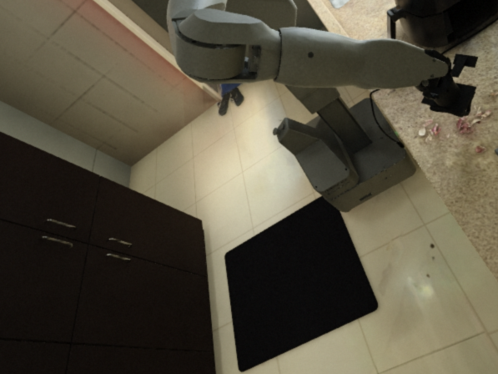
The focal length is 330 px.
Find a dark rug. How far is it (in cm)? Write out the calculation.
Pixel: (311, 268)
Endpoints: (262, 231), (312, 339)
Size in pixels = √((312 - 262)² + (339 - 231)²) = 119 px
True size ≈ 72.9 cm
Depth = focal length × true size / size in pixels = 330 × 72.9 / 119 = 202.2 cm
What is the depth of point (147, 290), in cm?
178.7
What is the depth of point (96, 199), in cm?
184.6
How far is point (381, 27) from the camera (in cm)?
130.7
